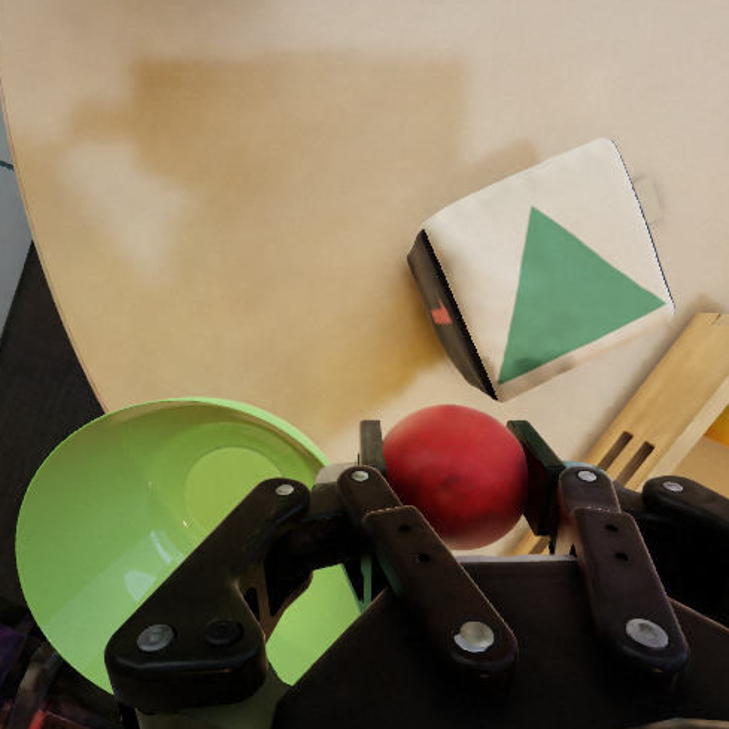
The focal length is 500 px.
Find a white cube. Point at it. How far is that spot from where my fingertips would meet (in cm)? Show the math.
Where the fingertips would meet: pixel (442, 448), depth ≈ 17.4 cm
White cube: pixel (521, 289), depth ≈ 19.1 cm
Ahead = object depth - fingertip depth = 19.1 - 17.4 = 1.7 cm
Right of the fingertips ≈ 3.3 cm
Down from the fingertips ≈ -5.9 cm
Straight-line distance = √(ahead² + right² + down²) = √(1.7² + 3.3² + (-5.9)²) = 7.0 cm
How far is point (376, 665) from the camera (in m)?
0.076
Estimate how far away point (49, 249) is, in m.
0.266
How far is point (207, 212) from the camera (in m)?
0.262
